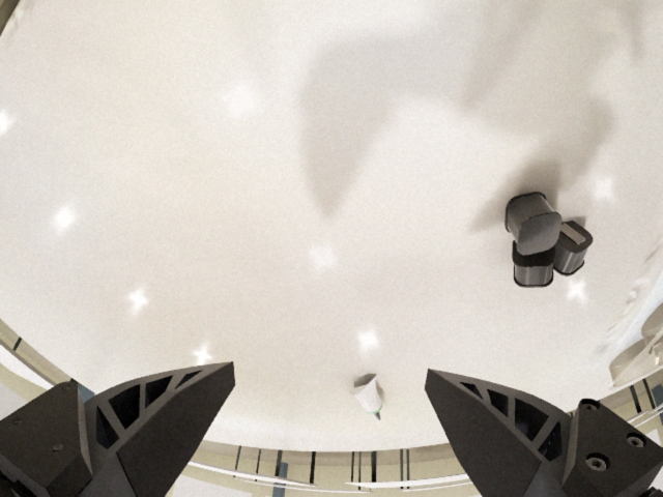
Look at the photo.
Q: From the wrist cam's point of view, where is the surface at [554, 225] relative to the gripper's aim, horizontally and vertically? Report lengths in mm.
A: Right 116 millimeters, then up 69 millimeters
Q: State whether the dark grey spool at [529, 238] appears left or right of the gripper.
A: Right
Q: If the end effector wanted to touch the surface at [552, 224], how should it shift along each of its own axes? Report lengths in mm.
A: Right 114 millimeters, then up 70 millimeters, then forward 19 millimeters
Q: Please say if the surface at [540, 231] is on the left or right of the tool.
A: Right
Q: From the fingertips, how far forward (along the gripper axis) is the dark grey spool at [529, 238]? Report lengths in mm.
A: About 26 millimeters
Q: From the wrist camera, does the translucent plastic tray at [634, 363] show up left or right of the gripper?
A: Right
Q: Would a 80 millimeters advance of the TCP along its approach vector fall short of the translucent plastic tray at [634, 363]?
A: Yes
